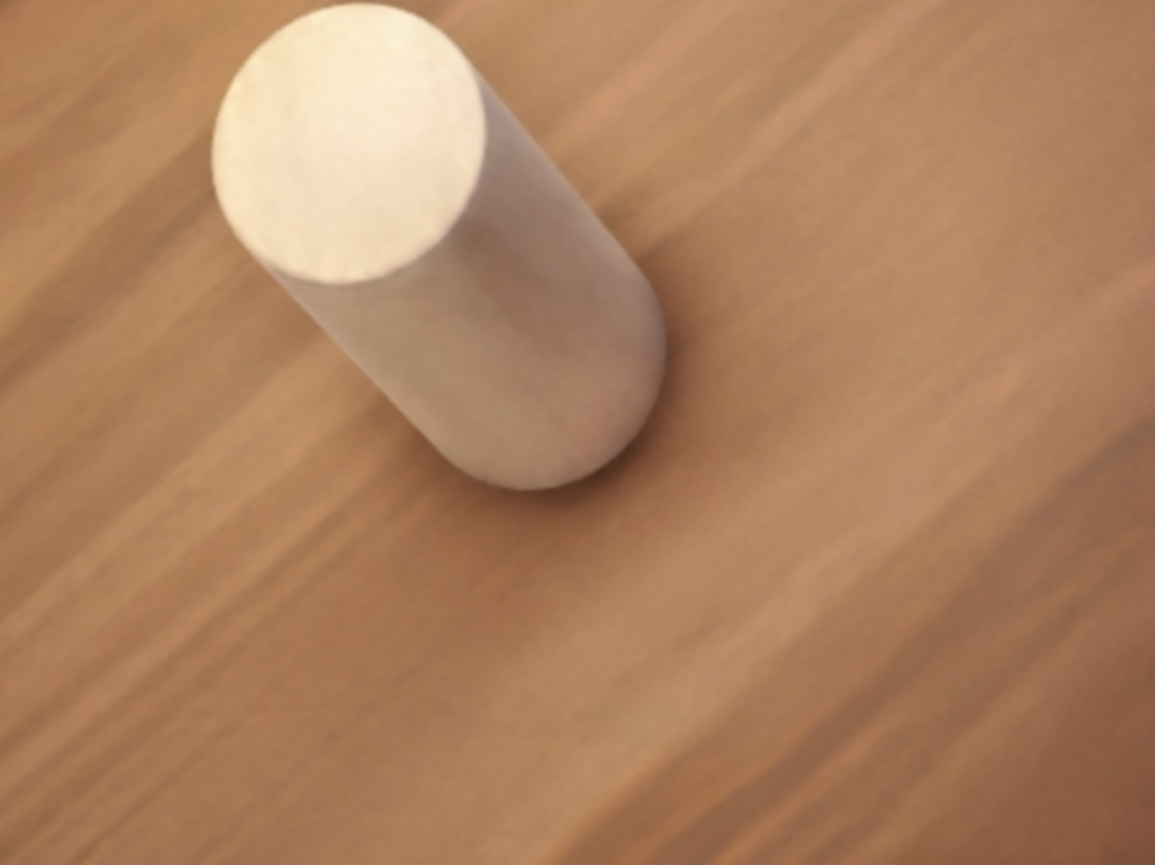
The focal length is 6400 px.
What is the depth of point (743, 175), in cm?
73.6
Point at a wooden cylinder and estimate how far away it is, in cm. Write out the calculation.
Location: (370, 245)
Edge pixels: (336, 343), (544, 154)
Apparent size = sqrt((544 - 336)**2 + (343 - 154)**2) = 281 px
True size ~ 3.1 cm
Distance = focal length * true size / apparent size = 6400 * 3.1 / 281 = 70.6 cm
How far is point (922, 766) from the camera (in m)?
0.71
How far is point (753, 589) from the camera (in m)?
0.72
